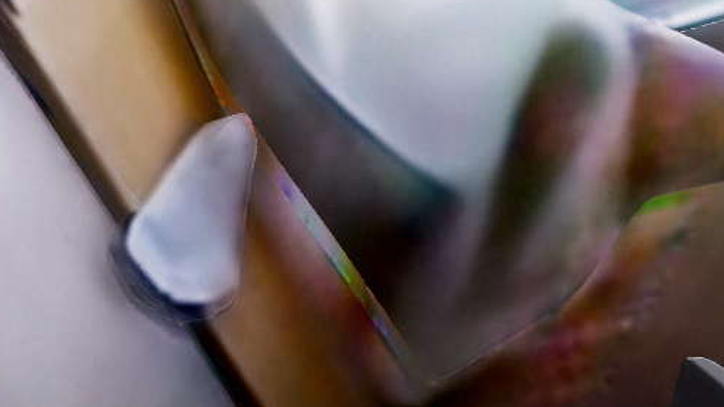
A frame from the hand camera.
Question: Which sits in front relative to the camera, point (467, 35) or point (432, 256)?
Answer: point (467, 35)

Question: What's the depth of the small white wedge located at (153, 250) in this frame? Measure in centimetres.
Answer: approx. 65.2 cm

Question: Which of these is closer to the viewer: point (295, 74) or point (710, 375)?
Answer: point (710, 375)

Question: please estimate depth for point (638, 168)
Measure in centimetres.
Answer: approx. 74.6 cm

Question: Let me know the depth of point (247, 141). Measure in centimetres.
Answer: approx. 74.7 cm

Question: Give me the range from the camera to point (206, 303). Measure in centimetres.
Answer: approx. 69.9 cm

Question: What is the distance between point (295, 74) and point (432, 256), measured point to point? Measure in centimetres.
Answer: approx. 22.7 cm

